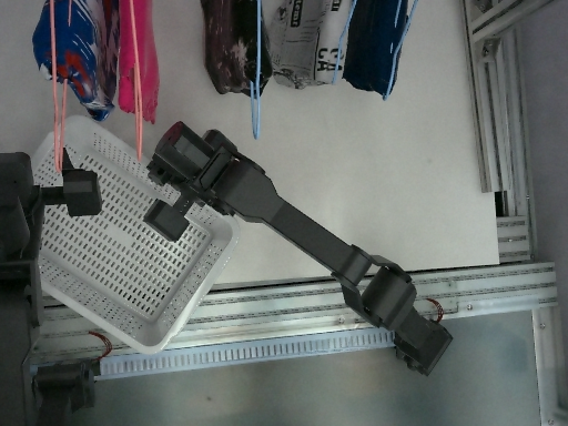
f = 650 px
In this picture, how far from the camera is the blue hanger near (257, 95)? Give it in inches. 33.1
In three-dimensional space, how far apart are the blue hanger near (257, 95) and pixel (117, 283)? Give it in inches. 18.7
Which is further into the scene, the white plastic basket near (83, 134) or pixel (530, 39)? pixel (530, 39)
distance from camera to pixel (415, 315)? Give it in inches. 38.0
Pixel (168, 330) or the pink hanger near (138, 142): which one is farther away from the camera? pixel (168, 330)
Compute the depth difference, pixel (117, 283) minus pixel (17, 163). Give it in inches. 16.1
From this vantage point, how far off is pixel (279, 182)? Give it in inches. 47.0
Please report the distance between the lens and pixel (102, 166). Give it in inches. 44.5
